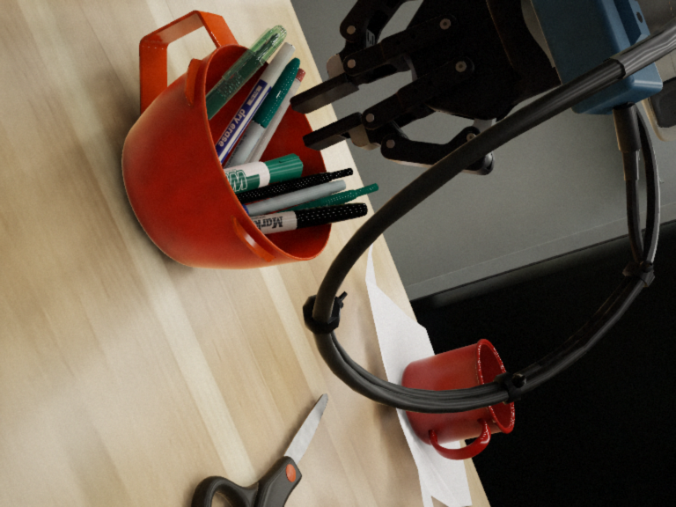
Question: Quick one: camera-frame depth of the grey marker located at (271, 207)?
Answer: 0.502 meters

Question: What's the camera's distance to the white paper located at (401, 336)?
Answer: 0.772 meters

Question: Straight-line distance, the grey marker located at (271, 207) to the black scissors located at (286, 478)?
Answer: 0.173 meters

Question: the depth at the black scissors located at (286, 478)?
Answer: 0.501 meters

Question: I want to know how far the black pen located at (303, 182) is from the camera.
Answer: 0.514 meters

